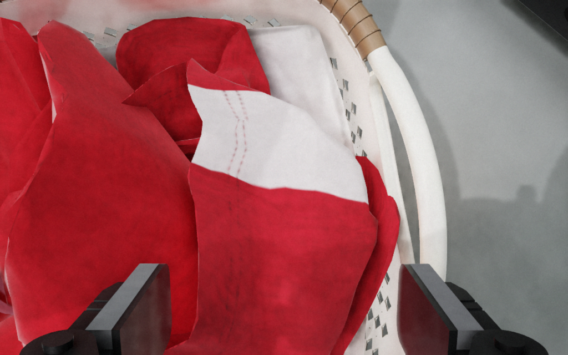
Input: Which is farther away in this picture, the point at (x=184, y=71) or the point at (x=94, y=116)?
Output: The point at (x=184, y=71) is farther.
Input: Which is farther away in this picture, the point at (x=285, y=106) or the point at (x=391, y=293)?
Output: The point at (x=391, y=293) is farther.
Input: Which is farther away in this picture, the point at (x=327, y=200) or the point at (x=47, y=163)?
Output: The point at (x=327, y=200) is farther.
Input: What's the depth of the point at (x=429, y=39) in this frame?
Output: Around 12.6 inches.
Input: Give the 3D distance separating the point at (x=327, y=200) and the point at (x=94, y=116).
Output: Straight line: 3.6 inches.
